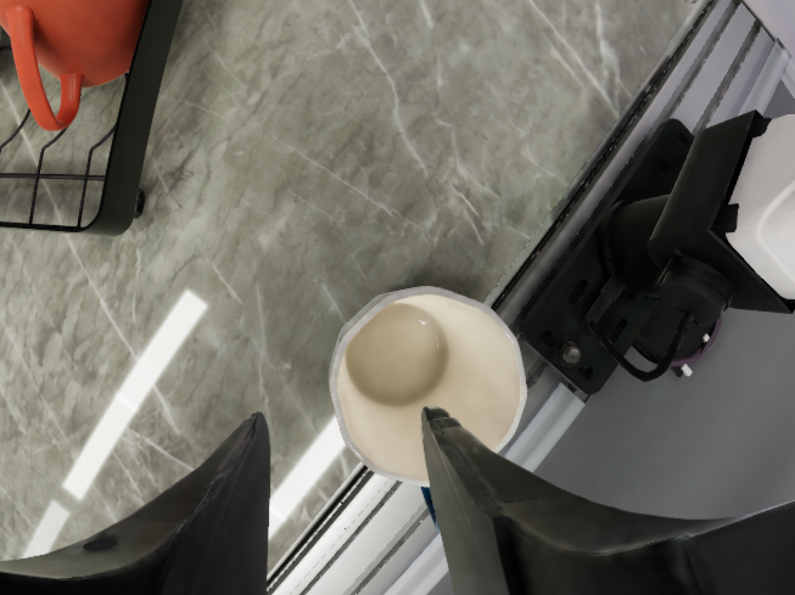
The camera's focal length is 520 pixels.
### lateral delta fingertips to the orange cup at (99, 12)
Measure in centimeters.
10.9cm to the left

### What's the approach-axis offset to the orange cup at (99, 12) from the fingertips, in centimeters?
about 18.6cm

### Please report the distance between the lens and the black dish rack at (166, 15). Measure in centimeters.
about 24.1cm

### How far is it from the fingertips to the spot at (132, 389), in centimeters?
about 22.6cm

### Tell me how much farther the gripper must advance to line up with the spot at (416, 405). Measure in centimeters.
about 9.0cm

